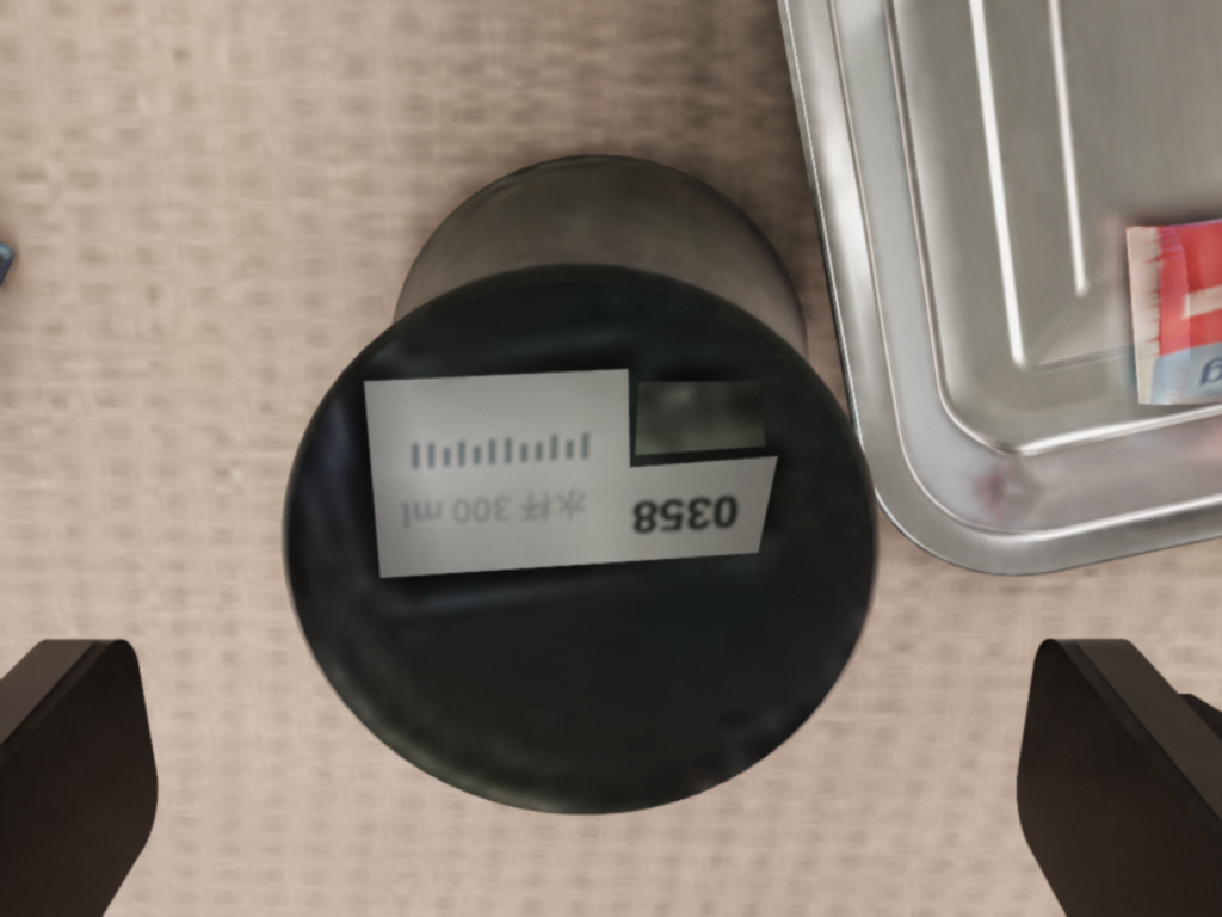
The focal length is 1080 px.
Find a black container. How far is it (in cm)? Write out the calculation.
Position in the image: (686, 490)
Opposite edges: (366, 346), (849, 666)
Size in pixels = sqrt((849 - 366)^2 + (666 - 346)^2) = 579 px
Physical size: about 7.8 cm
Depth = focal length * physical size / size in pixels = 1080 * 7.8 / 579 = 14.5 cm
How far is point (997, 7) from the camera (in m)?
0.209
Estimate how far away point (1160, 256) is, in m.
0.218
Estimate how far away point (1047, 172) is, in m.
0.219
